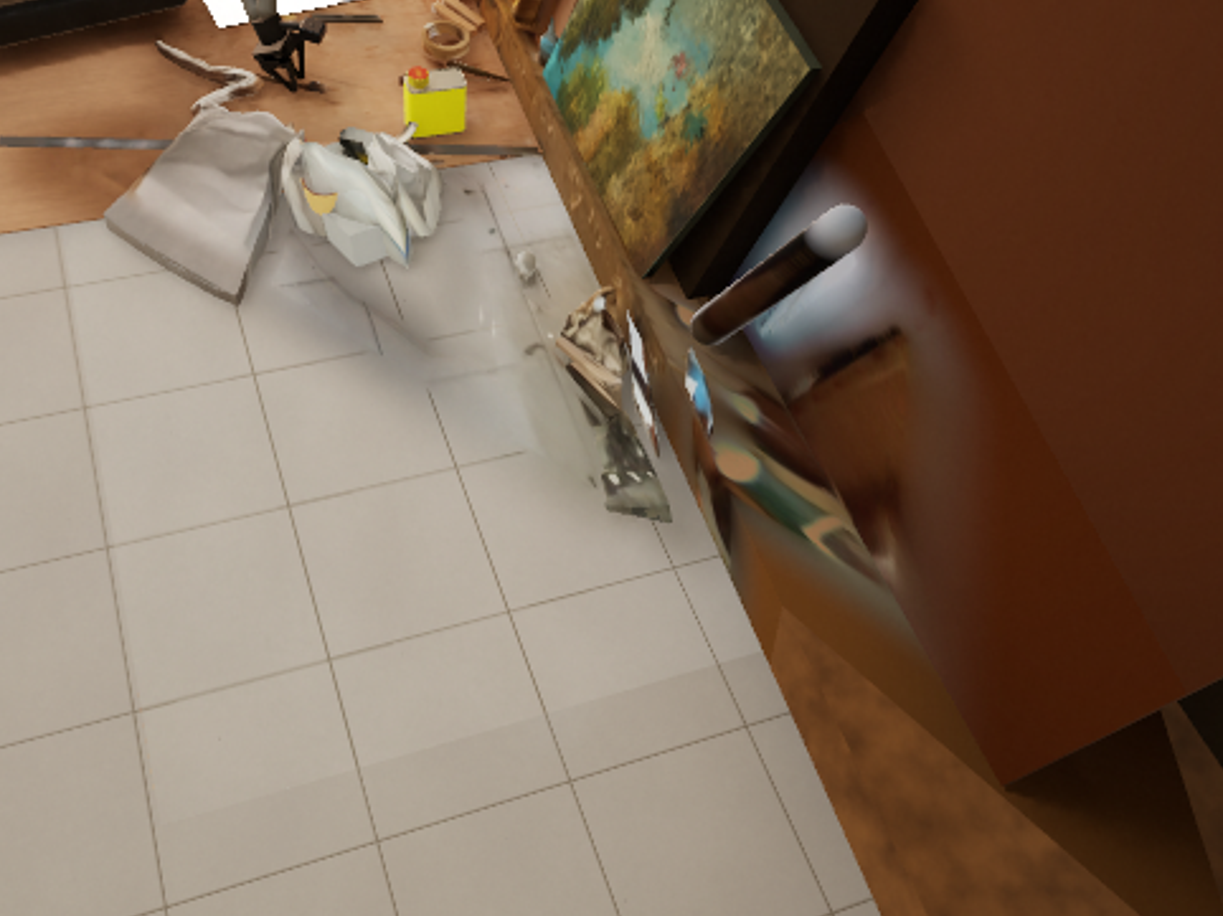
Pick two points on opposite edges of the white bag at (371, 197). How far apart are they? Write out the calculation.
Physical size ≈ 28.5 cm
Opposite edges: (287, 205), (441, 192)
Size in pixels = √((441 - 287)² + (205 - 192)²) = 155 px
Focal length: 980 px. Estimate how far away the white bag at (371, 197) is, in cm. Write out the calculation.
Depth = focal length × physical size / size in pixels = 980 × 28.5 / 155 = 180.2 cm
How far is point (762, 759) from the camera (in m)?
1.377
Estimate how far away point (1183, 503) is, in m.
1.065
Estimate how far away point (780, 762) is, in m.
1.377
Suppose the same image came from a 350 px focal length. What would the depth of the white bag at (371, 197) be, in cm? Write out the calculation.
Depth = focal length × physical size / size in pixels = 350 × 28.5 / 155 = 64.4 cm
